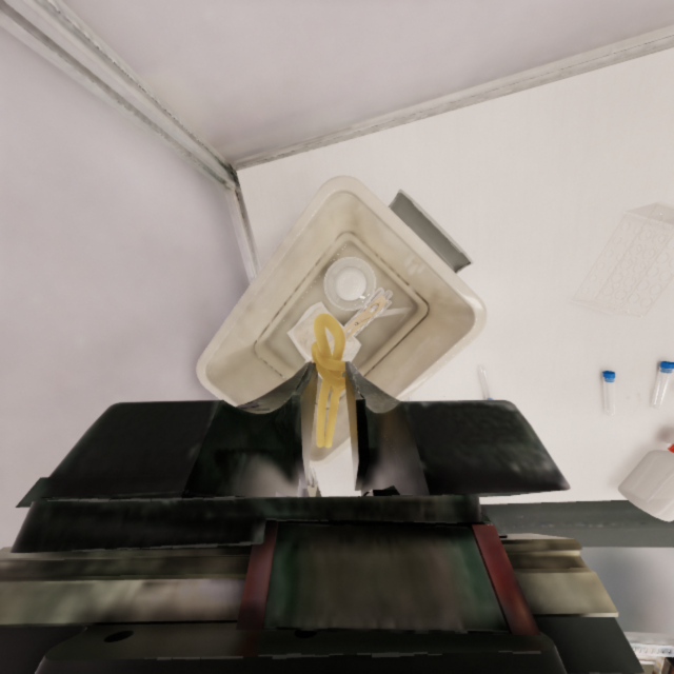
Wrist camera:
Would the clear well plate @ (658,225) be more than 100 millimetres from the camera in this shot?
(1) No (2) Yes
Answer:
2
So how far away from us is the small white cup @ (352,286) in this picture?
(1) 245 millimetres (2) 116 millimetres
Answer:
1
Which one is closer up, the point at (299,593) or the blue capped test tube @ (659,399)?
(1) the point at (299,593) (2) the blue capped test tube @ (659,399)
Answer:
1
